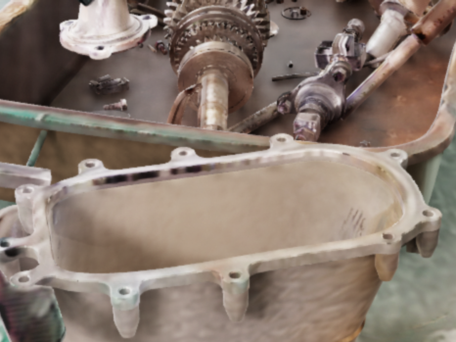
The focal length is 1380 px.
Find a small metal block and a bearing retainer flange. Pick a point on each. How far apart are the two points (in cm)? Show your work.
Small metal block: at (106, 83), depth ≈ 134.7 cm
Bearing retainer flange: at (117, 35), depth ≈ 118.9 cm
Offset across the image ≈ 4.3 cm
Depth offset = 134.7 − 118.9 = 15.8 cm
Distance = √(offset across the image² + depth offset²) = √(4.3² + 15.8²) = 16.4 cm
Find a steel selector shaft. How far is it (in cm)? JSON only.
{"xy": [339, 63], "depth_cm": 125.8}
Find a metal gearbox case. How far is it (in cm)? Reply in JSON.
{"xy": [313, 252], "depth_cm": 85.0}
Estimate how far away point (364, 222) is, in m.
0.954
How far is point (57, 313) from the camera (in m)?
0.799
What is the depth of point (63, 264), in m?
0.936
